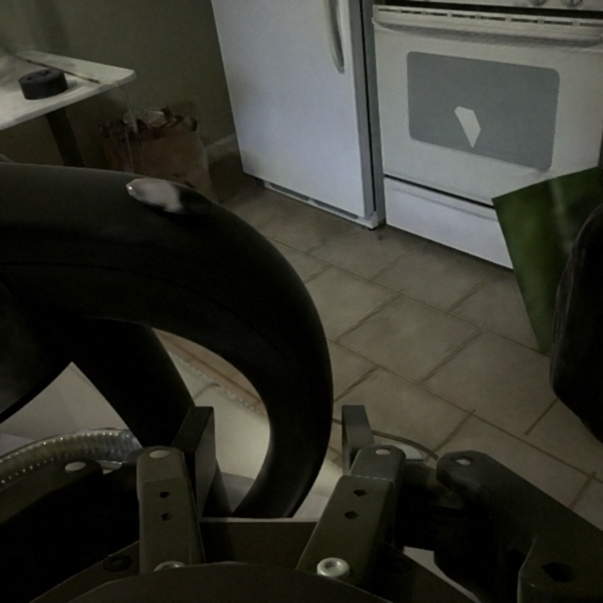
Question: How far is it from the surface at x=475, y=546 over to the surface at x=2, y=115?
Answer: 73.6 inches

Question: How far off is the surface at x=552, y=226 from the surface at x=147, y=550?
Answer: 67.5 inches

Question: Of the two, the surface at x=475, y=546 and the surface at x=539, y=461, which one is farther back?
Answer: the surface at x=539, y=461

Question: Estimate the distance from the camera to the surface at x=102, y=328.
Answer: 7.6 inches

